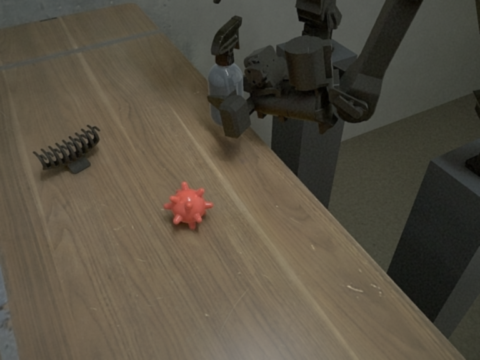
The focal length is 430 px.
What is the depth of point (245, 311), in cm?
54.7
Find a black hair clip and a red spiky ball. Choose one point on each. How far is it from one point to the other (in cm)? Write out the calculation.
Black hair clip: at (72, 162), depth ≈ 73.8 cm
Red spiky ball: at (190, 205), depth ≈ 60.5 cm
Difference in the image plane ≈ 22.5 cm
Depth difference = 73.8 - 60.5 = 13.3 cm
Total distance = sqrt(difference in the image plane^2 + depth difference^2) = sqrt(22.5^2 + 13.3^2) = 26.1 cm
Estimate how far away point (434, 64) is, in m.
2.16
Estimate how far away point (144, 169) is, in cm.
74.2
